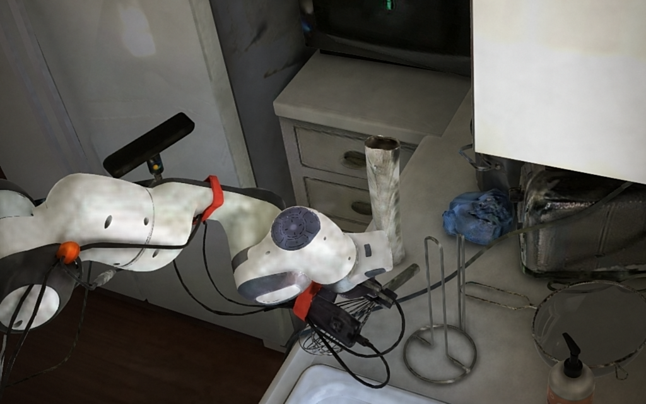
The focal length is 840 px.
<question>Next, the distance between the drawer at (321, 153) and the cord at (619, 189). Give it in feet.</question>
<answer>2.9 feet</answer>
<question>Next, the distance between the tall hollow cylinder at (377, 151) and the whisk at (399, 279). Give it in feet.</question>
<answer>0.8 feet</answer>
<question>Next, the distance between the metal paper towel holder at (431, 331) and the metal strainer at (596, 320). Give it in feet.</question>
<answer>0.9 feet</answer>
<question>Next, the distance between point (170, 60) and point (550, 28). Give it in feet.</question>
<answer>3.7 feet</answer>
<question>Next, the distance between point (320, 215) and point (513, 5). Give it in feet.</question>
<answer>1.4 feet</answer>
